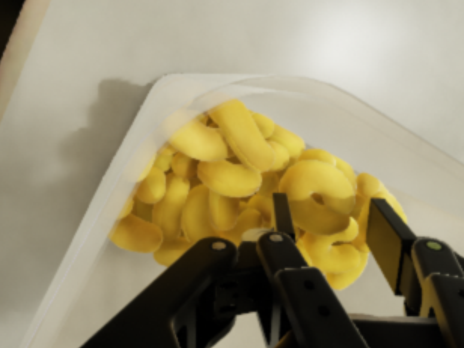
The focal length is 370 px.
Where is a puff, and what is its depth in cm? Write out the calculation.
Location: (330, 219)
Edges: (303, 161), (335, 233)
Span in the image = √((335 − 303)² + (233 − 161)²) = 79 px
Physical span ≈ 3.6 cm
Distance = focal length × physical span ÷ span in the image = 370 × 3.6 ÷ 79 = 16.9 cm
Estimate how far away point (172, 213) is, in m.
0.168
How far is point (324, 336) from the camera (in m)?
0.074
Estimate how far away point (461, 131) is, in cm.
24.8
